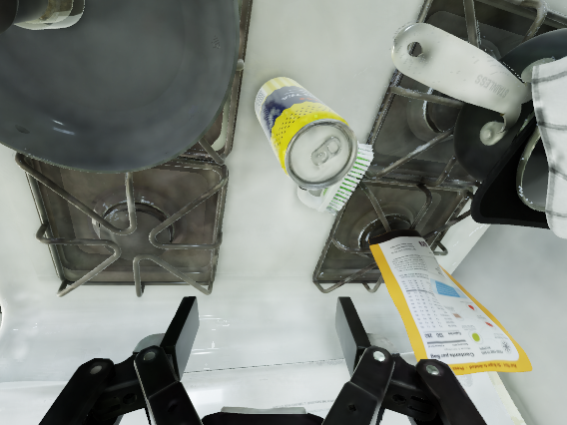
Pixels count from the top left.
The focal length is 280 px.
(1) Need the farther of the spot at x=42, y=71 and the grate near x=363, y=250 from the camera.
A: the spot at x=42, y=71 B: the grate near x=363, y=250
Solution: B
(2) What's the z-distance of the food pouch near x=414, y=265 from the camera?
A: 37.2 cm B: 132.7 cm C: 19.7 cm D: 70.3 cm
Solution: A
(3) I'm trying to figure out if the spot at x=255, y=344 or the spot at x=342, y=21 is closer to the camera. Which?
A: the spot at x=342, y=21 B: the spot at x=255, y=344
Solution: A
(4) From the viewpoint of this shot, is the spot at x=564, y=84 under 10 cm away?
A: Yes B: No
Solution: B
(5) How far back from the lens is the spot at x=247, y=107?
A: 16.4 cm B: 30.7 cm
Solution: B
